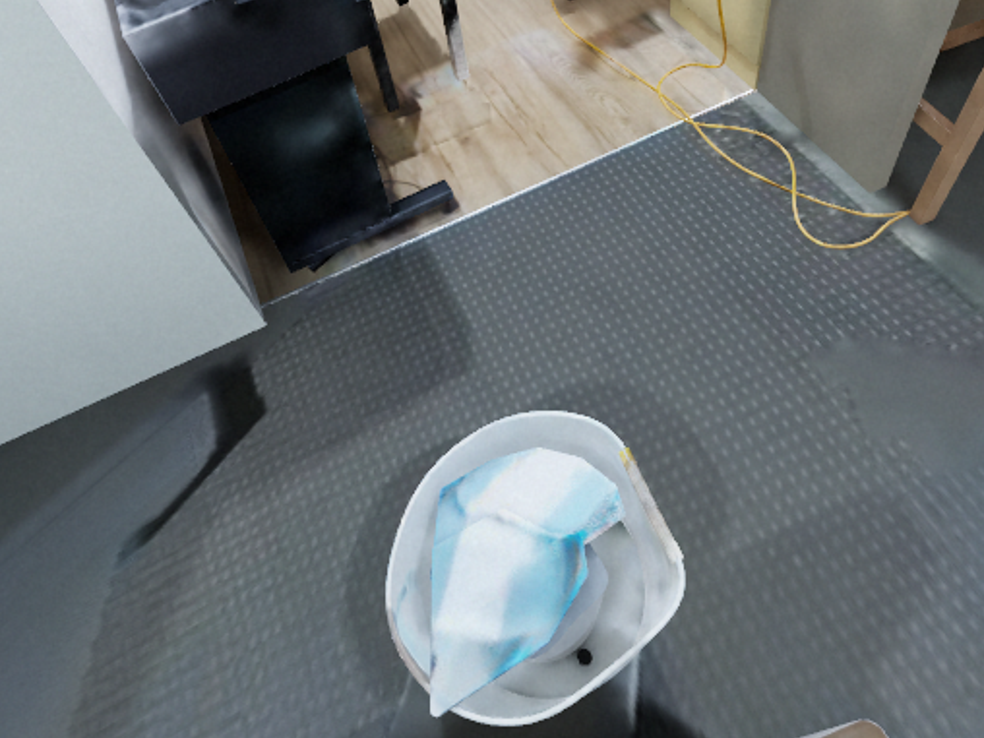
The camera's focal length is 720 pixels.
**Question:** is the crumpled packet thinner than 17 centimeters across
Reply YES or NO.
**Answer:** NO

